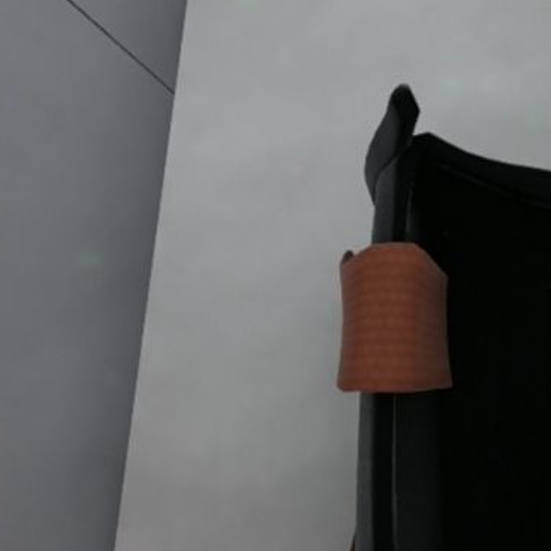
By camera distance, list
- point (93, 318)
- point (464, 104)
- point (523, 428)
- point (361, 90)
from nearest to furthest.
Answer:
point (523, 428)
point (464, 104)
point (361, 90)
point (93, 318)

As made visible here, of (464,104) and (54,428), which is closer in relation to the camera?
(464,104)

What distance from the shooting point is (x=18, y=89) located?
0.288m

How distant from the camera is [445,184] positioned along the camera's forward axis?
8.8 cm

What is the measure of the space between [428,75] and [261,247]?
0.489 ft

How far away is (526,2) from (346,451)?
0.279 meters

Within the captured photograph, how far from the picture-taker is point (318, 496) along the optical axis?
232 mm

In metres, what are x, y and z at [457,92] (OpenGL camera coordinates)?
(0.110, 0.109, -0.242)

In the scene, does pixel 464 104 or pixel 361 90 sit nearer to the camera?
pixel 464 104

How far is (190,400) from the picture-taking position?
28.1 cm

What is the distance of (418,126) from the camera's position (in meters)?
0.249

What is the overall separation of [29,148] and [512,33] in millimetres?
299

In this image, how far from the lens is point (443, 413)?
0.335 ft

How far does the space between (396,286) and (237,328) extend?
20.7 cm

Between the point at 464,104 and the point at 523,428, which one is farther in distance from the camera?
the point at 464,104

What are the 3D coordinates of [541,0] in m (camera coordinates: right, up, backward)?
(0.156, 0.161, -0.230)

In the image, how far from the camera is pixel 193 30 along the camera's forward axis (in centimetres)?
35.1

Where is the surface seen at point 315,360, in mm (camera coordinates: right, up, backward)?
(25, -49, -249)

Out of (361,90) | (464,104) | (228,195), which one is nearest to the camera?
(464,104)

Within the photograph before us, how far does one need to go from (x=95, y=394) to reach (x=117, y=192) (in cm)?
14.8

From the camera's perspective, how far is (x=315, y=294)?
25.7 cm

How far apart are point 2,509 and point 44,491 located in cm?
2.4

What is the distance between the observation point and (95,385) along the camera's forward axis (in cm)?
32.0
